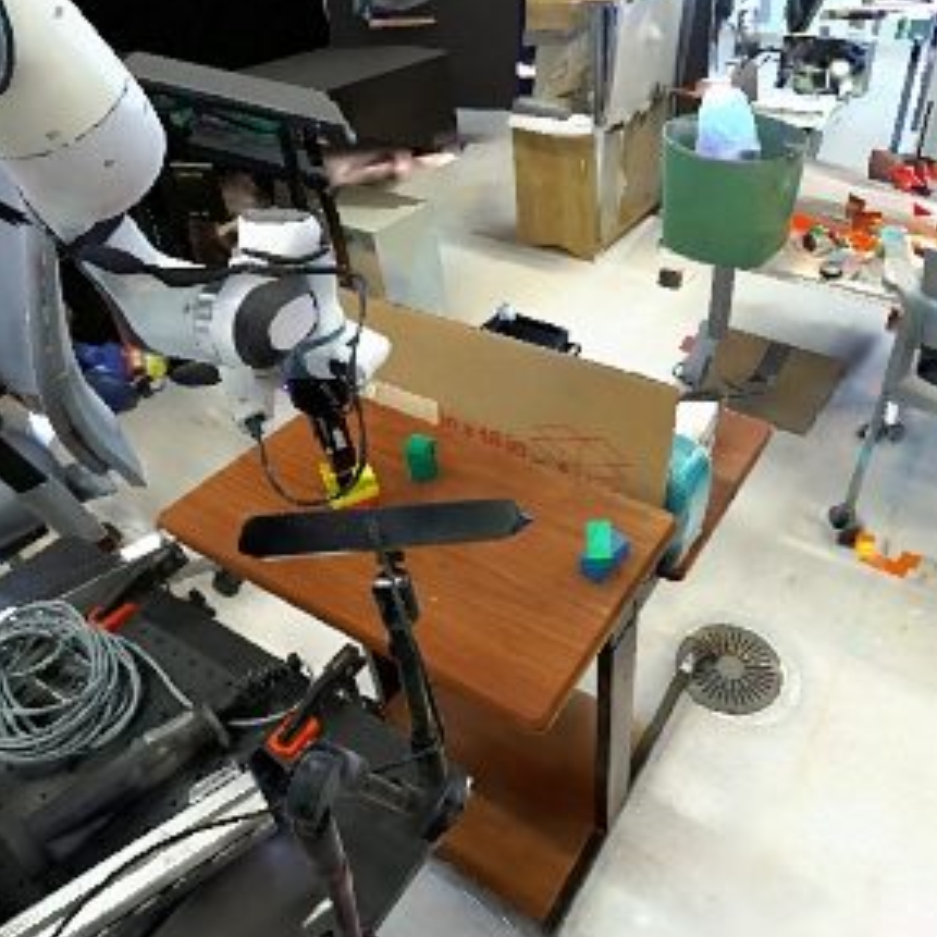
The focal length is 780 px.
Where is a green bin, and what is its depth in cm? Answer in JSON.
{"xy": [723, 210], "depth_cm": 182.2}
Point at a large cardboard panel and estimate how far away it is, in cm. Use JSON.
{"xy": [461, 367], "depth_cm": 113.5}
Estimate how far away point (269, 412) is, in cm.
82.8
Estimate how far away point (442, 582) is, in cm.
92.5
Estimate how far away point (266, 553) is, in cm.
49.2
